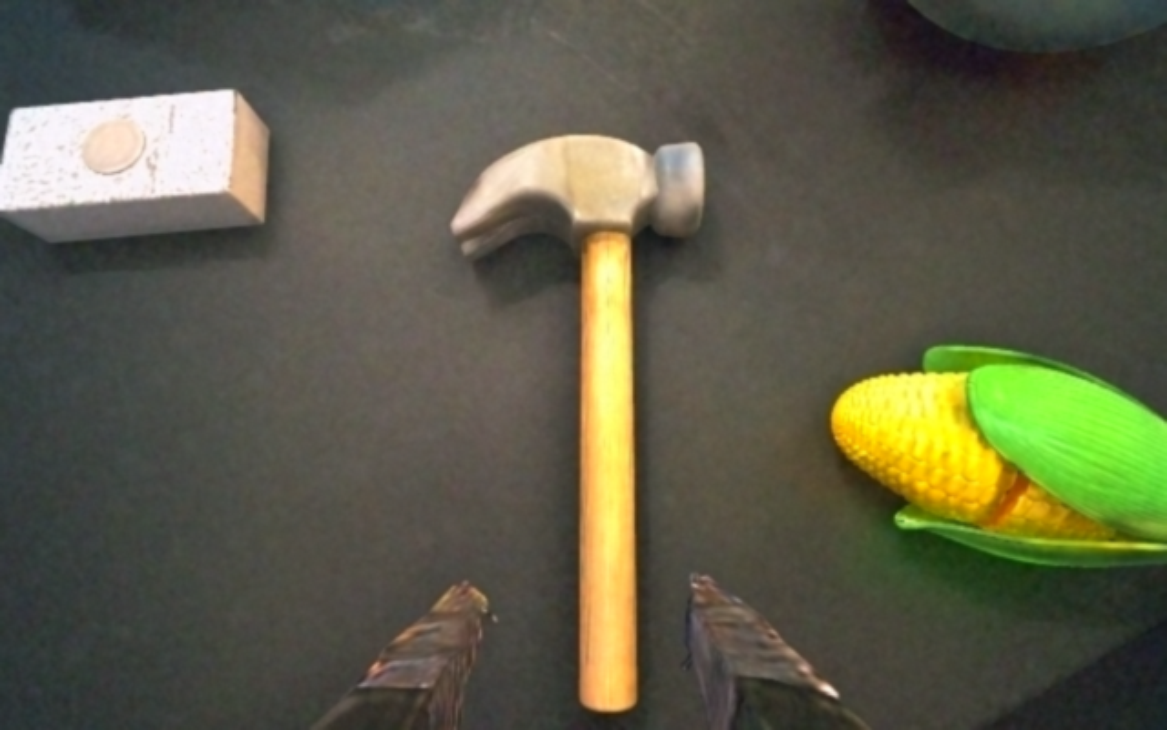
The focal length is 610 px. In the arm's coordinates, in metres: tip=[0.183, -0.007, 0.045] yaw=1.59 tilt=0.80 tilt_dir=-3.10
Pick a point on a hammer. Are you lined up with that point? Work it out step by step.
Hammer: at (560, 187)
Spot straight below the gripper: (591, 581)
Gap right in the picture: about -0.009 m
Gap up in the picture: about 0.105 m
Picture right, in the arm's axes = (cos(yaw), sin(yaw)) = (cos(1.59), sin(1.59)) = (-0.019, 1.000)
Picture up, in the arm's axes = (-sin(yaw), cos(yaw)) = (-1.000, -0.019)
Move = gap right * picture right + gap up * picture up = -0.009 * (-0.019, 1.000) + 0.105 * (-1.000, -0.019) = (-0.105, -0.011) m
Target = tip + move = (0.183, -0.007) + (-0.105, -0.011) = (0.078, -0.018) m
Length of the move = sqrt((-0.105)^2 + (-0.011)^2) = 0.106 m
Lined up (within 0.02 m)? 0.106 >= 0.02, so no
